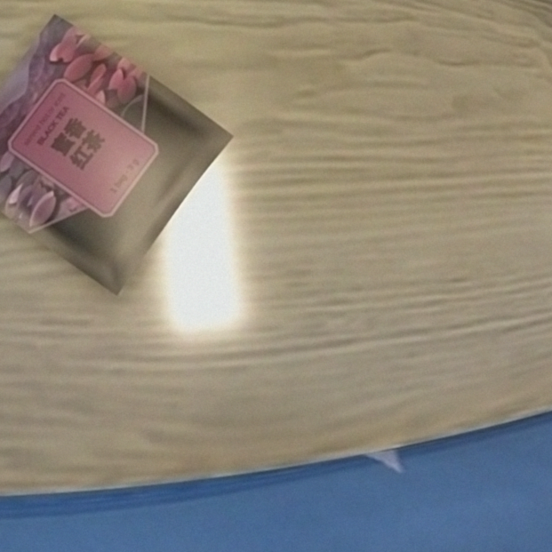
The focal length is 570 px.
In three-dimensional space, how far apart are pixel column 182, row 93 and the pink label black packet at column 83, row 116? 4.2 centimetres
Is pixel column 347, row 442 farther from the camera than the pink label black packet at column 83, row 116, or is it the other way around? pixel column 347, row 442
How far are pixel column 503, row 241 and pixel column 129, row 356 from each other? 18.4 centimetres
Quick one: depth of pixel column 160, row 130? 21.5 centimetres
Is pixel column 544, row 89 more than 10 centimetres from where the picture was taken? yes
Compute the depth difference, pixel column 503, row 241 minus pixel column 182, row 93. 4.5 centimetres
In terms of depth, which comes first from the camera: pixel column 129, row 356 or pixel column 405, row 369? pixel column 129, row 356
